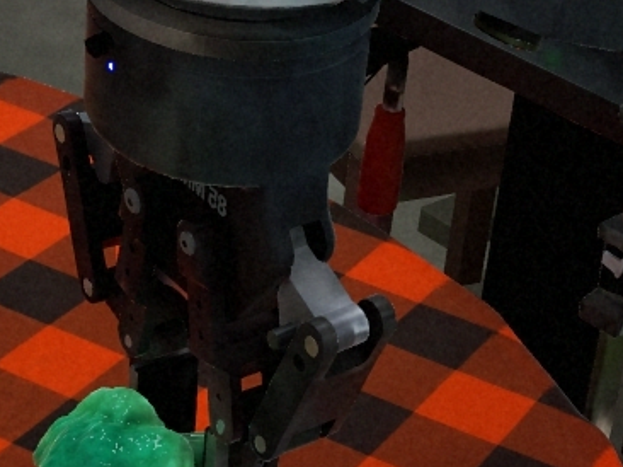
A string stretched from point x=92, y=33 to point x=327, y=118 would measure 6.3 centimeters.
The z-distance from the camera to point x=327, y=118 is 50.8 centimeters.
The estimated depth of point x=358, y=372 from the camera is 52.8 centimeters.
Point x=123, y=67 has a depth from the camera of 50.0 centimeters.
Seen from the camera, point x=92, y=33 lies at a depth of 50.9 centimeters.
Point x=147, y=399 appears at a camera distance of 59.5 centimeters.
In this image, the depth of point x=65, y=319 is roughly 88.4 centimeters.
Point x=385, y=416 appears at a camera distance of 84.4 centimeters.
